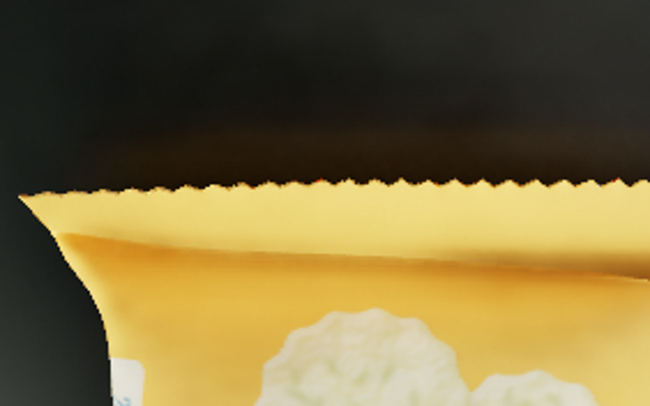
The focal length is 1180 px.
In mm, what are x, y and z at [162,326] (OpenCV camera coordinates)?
(-17, 13, 121)

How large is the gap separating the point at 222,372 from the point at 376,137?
0.035 m

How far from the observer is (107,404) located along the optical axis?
5.56 inches

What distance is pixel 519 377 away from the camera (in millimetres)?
116

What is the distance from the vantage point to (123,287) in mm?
123

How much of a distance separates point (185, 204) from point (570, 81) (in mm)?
48

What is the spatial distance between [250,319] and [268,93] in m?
0.028

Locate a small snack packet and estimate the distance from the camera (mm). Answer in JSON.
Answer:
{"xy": [515, 379], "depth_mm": 116}

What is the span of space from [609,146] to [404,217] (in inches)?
1.20

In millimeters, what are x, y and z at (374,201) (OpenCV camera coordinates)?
(5, 0, 121)

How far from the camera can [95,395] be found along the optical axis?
141 mm

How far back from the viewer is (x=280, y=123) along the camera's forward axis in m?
0.137

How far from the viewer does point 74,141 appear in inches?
5.41

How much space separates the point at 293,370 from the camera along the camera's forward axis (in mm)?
120

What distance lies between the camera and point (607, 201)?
4.70 inches
